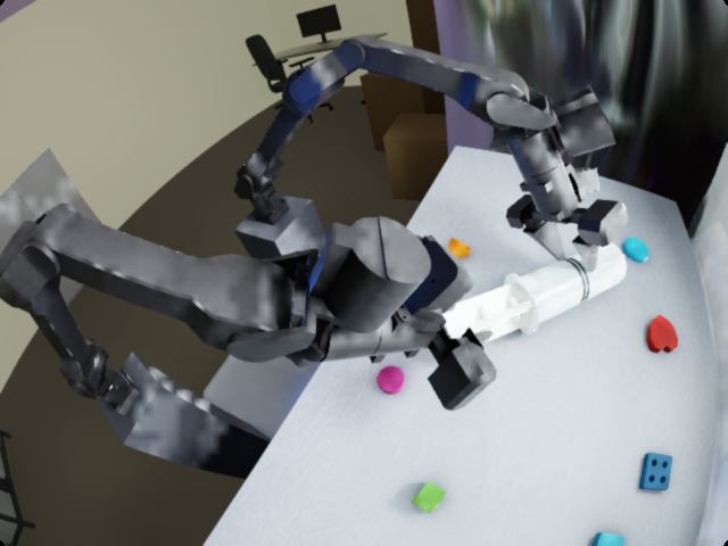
Is the spot at [255, 340] out past 10 centimeters from the camera?

yes

Find the depth of the red heart-shaped block at [660, 337]. Give it in centimeters. Round it.

~30 centimeters

Need the closer of the teal round block at [639, 255] and the spot at [254, 389] to the camera.

the teal round block at [639, 255]

Along the viewing direction, how far away is the magenta block at [387, 379], in centimeters? Round it.

~37 centimeters

What is the true 3D distance from the green cube at [430, 496] to the blue block at [653, 471], in centimeters? Round it.

~29 centimeters

How far away does the green cube at [430, 496] sit from the point where this was shot, in centimeters? Round it.

~26 centimeters

